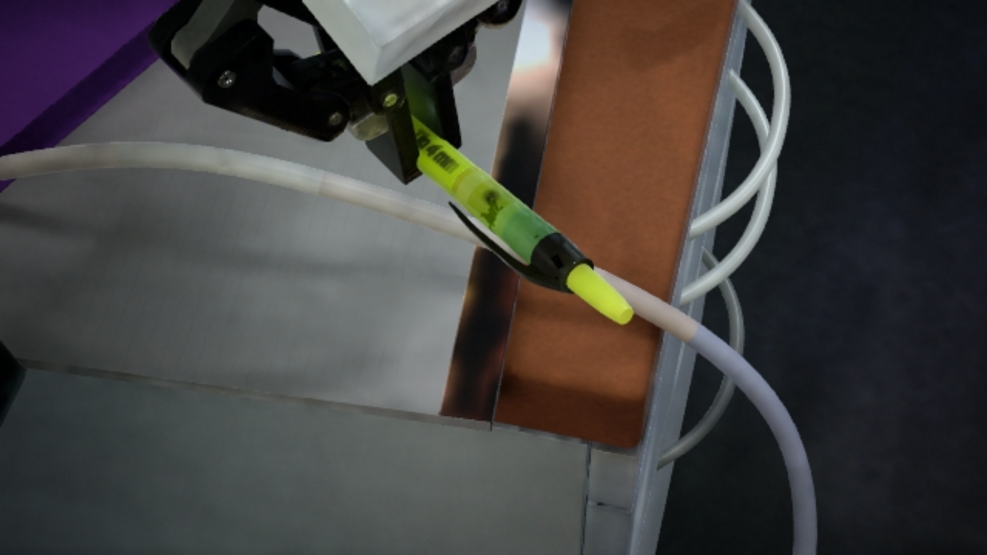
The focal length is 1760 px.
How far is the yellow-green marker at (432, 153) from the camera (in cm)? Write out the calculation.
Actual size ≈ 1.2 cm
Opposite edges: (419, 170), (444, 140)
Size in pixels = √((444 − 419)² + (170 − 140)²) = 39 px
Distance from the camera = focal length × actual size / size in pixels = 1760 × 1.2 / 39 = 54.2 cm
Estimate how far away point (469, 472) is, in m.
0.693
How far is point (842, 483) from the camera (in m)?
1.242
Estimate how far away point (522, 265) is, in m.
0.500
